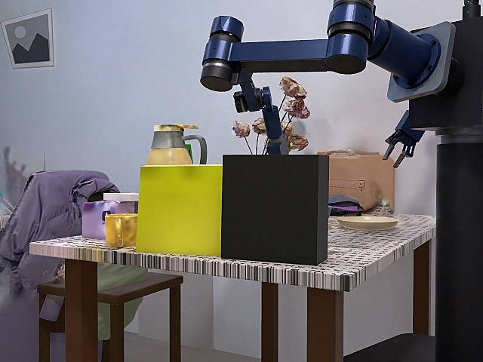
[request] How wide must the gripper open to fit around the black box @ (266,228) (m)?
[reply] 0.22 meters
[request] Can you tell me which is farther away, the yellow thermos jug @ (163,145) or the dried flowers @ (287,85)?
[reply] the dried flowers
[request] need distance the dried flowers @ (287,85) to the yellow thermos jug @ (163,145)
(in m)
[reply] 0.87 meters
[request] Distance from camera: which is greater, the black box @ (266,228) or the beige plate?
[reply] the beige plate
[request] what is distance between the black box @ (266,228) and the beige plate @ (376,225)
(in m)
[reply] 0.64 meters
